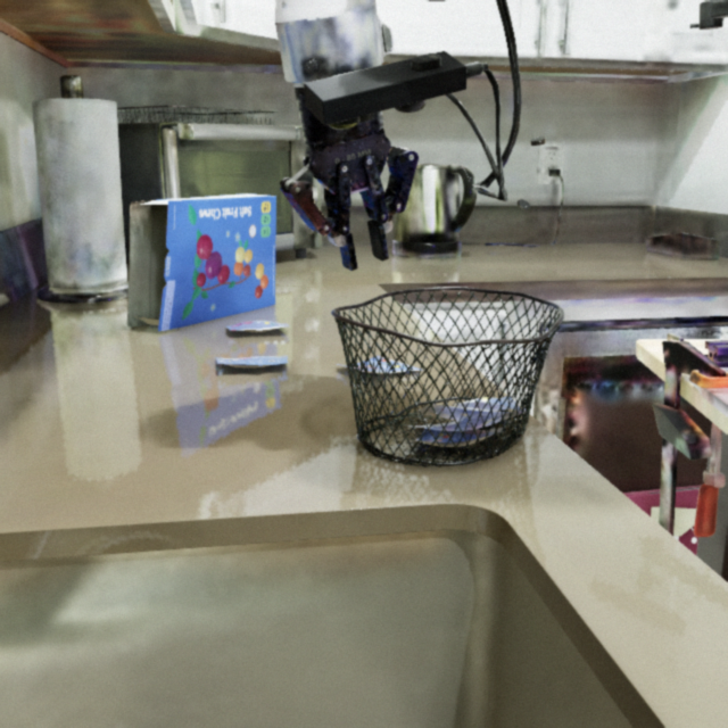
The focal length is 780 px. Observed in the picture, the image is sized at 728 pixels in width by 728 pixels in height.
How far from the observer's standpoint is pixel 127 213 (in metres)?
1.496

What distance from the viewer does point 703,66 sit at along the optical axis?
1.809 m

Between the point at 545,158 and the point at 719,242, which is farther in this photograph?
the point at 545,158

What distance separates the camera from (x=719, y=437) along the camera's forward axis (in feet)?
2.769

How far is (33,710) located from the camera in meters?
0.517

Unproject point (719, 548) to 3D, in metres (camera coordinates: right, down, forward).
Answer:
(0.408, 0.212, 0.896)

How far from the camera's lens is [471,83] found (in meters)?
2.017

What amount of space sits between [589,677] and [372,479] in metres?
0.213

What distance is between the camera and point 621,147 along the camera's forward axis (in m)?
2.127

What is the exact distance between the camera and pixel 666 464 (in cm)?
92.8

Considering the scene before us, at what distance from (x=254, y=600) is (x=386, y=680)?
0.384ft

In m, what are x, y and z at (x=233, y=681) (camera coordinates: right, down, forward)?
(-0.090, 0.219, 0.537)

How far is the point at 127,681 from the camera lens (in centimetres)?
52.4

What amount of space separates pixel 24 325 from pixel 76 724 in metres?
0.671

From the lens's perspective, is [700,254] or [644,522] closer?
[644,522]

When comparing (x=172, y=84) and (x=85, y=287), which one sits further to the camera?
(x=172, y=84)

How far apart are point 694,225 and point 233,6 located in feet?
4.149
